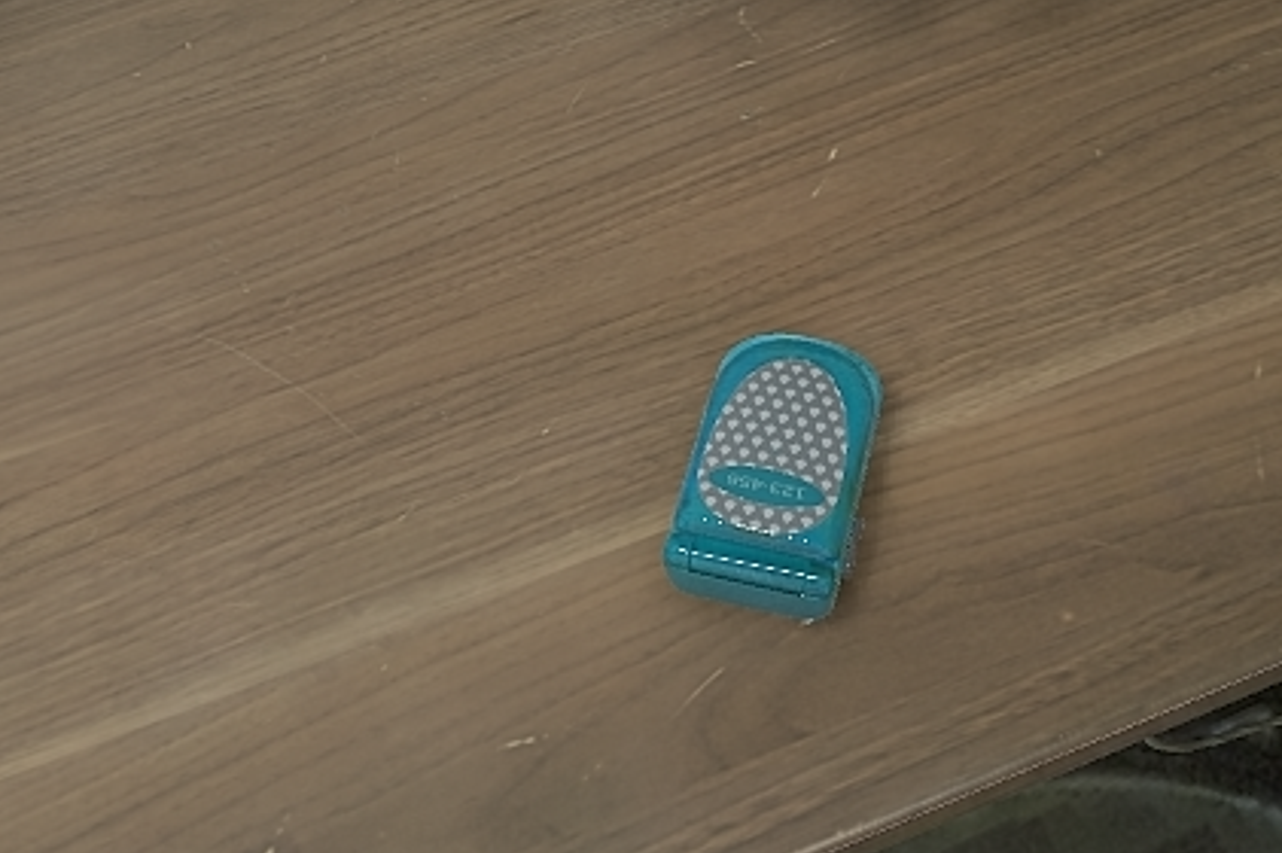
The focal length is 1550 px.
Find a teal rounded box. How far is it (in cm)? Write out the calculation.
Pixel: (802, 540)
Endpoints: (747, 608), (810, 338)
Size in pixels = √((810 - 747)² + (608 - 338)²) = 277 px
True size ≈ 8.6 cm
Depth = focal length × true size / size in pixels = 1550 × 8.6 / 277 = 48.1 cm
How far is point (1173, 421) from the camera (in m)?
0.495
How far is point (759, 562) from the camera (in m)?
0.445
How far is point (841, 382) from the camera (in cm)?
47.0
